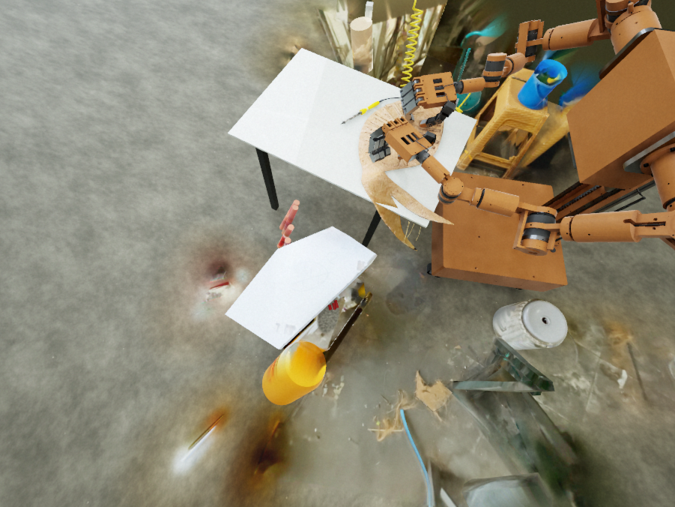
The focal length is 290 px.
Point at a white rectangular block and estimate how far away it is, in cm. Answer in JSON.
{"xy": [297, 277], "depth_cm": 113.6}
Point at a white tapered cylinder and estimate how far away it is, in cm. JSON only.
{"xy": [534, 323], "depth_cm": 144.3}
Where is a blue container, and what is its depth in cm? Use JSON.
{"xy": [548, 70], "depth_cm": 145.9}
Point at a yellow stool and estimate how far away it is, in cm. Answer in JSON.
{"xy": [515, 117], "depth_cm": 165.8}
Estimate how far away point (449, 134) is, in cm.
128.1
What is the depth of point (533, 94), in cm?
154.7
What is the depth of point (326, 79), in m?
1.368
